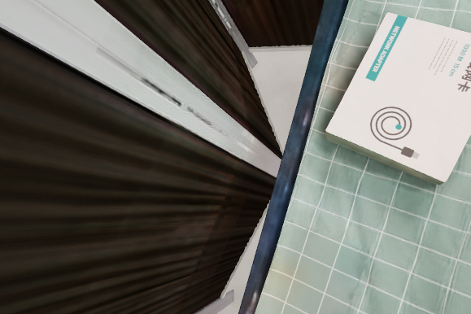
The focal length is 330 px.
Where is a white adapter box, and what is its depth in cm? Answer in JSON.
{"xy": [417, 133], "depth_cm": 46.0}
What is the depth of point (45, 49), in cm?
24.8
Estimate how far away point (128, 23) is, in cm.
32.9
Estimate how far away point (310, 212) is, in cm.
52.8
